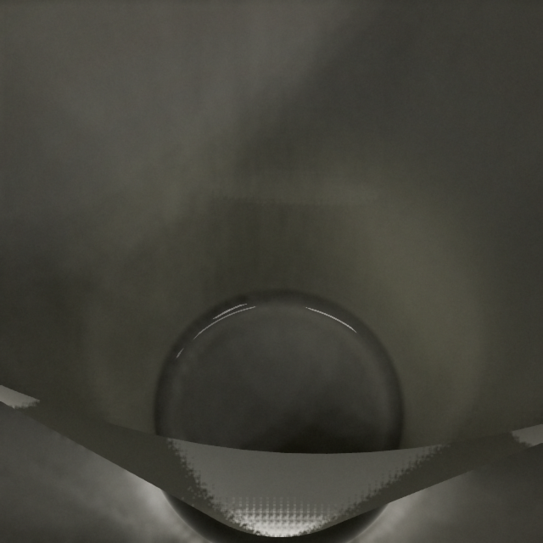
Query: Is distance camera to the point at [13, 200] smaller than 90 mm?
Result: Yep.
Query: Tell me how far into the scene the point at [25, 201] sits, measured from the camera.
Result: 65 mm.
Query: What's the range from the camera to the point at [98, 52]?
Result: 69 mm.
Query: Which one's nearer, the point at [423, 165] or the point at [8, 165]?
Result: The point at [8, 165].
